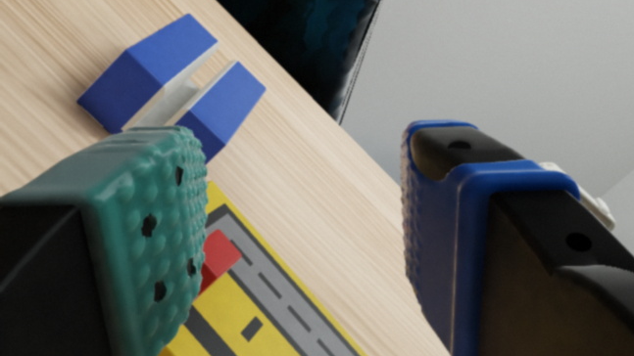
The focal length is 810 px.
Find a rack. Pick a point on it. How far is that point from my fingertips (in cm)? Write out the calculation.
Where the fingertips would meet: pixel (303, 157), depth ≈ 12.3 cm
Rack: pixel (167, 86), depth ≈ 30.6 cm
Forward = object depth - fingertip depth = 30.6 - 12.3 = 18.3 cm
Right of the fingertips ≈ -6.8 cm
Down from the fingertips ≈ -0.6 cm
Total distance = √(forward² + right² + down²) = √(18.3² + (-6.8)² + (-0.6)²) = 19.5 cm
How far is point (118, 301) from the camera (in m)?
0.095
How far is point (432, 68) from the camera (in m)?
1.699
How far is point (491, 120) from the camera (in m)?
1.947
